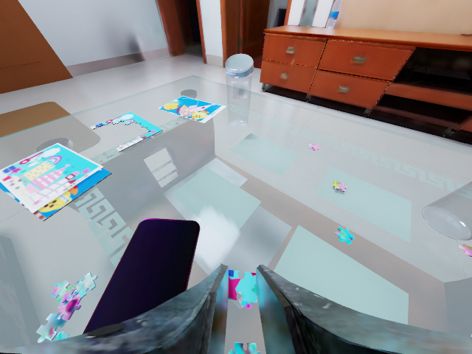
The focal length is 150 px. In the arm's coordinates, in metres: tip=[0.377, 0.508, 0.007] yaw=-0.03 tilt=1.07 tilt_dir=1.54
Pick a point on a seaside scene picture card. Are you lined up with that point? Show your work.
Seaside scene picture card: pixel (54, 178)
Spot straight below the gripper: (239, 281)
Offset right in the image ≈ -0.315 m
Offset up in the image ≈ 0.145 m
Image right, in the arm's axes = (cos(yaw), sin(yaw)) = (cos(-0.03), sin(-0.03)) = (1.000, -0.030)
Image up, in the arm's axes = (-sin(yaw), cos(yaw)) = (0.030, 1.000)
Move = offset right * image right + offset up * image up = -0.315 * (1.000, -0.030) + 0.145 * (0.030, 1.000) = (-0.311, 0.154) m
Target = tip + move = (0.377, 0.508) + (-0.311, 0.154) = (0.066, 0.662) m
Distance to move = sqrt((-0.311)^2 + 0.154^2) = 0.347 m
Lined up (within 0.02 m)? 0.347 >= 0.02, so no
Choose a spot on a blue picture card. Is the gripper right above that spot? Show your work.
Blue picture card: pixel (202, 111)
Spot straight below the gripper: (239, 281)
Offset right in the image ≈ -0.098 m
Offset up in the image ≈ 0.394 m
Image right, in the arm's axes = (cos(yaw), sin(yaw)) = (cos(-0.03), sin(-0.03)) = (1.000, -0.030)
Image up, in the arm's axes = (-sin(yaw), cos(yaw)) = (0.030, 1.000)
Move = offset right * image right + offset up * image up = -0.098 * (1.000, -0.030) + 0.394 * (0.030, 1.000) = (-0.086, 0.397) m
Target = tip + move = (0.377, 0.508) + (-0.086, 0.397) = (0.291, 0.905) m
Distance to move = sqrt((-0.086)^2 + 0.397^2) = 0.406 m
Lined up (within 0.02 m)? 0.406 >= 0.02, so no
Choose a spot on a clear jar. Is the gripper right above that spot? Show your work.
Clear jar: pixel (243, 91)
Spot straight below the gripper: (239, 281)
Offset right in the image ≈ 0.010 m
Offset up in the image ≈ 0.296 m
Image right, in the arm's axes = (cos(yaw), sin(yaw)) = (cos(-0.03), sin(-0.03)) = (1.000, -0.030)
Image up, in the arm's axes = (-sin(yaw), cos(yaw)) = (0.030, 1.000)
Move = offset right * image right + offset up * image up = 0.010 * (1.000, -0.030) + 0.296 * (0.030, 1.000) = (0.019, 0.296) m
Target = tip + move = (0.377, 0.508) + (0.019, 0.296) = (0.396, 0.804) m
Distance to move = sqrt(0.019^2 + 0.296^2) = 0.297 m
Lined up (within 0.02 m)? 0.297 >= 0.02, so no
